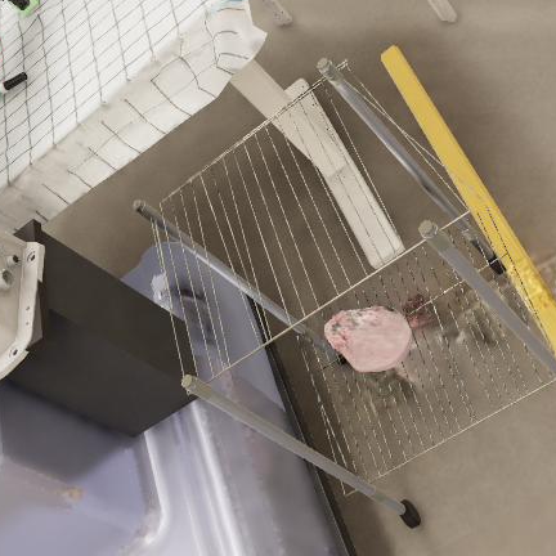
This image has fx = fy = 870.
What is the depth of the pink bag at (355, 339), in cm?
148.4
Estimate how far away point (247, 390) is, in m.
1.381
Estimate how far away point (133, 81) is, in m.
1.194
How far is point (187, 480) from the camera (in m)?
1.257
